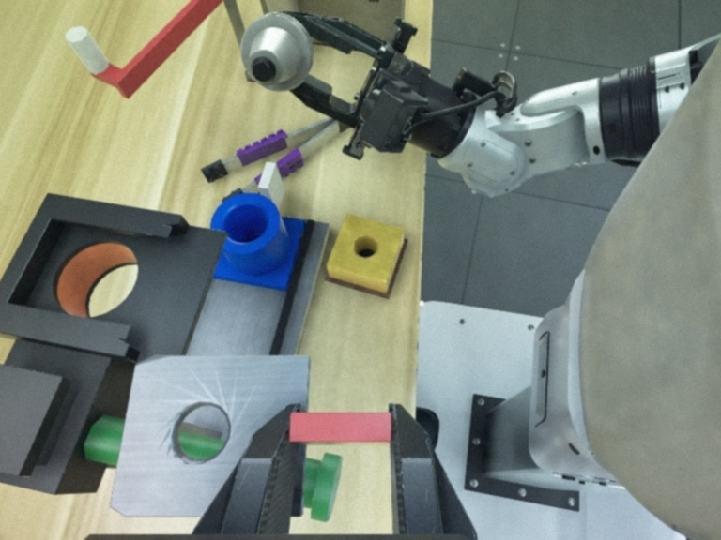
Prompt: Compute the depth of the block @ (353, 251) in camera coordinates. A rough figure will do.
Response: Maybe 15 inches.

Prompt: What's the distance to the point at (10, 7) from the camera position? A rough figure will do.
Response: Looks like 21 inches.

Prompt: How far back from the lens is the point at (223, 285)? A rough figure will do.
Response: About 15 inches.

Prompt: what is distance between the point at (263, 518) and the block @ (353, 251)
A rough figure will do.
Response: Just about 11 inches.

Prompt: From this vantage point, how far off is the point at (263, 518)? A rough figure will do.
Response: About 4 inches from the camera.

Prompt: Quick check: how far is the point at (10, 7) from the point at (601, 448)? A rough figure will do.
Response: It comes to 27 inches.

Prompt: Which is farther from the spot the photo was taken from, the point at (420, 51) or the point at (263, 23)?
Response: The point at (420, 51) is further.

Prompt: What's the distance from my viewpoint to the point at (601, 448)? A rough figure will do.
Response: Maybe 9 inches.

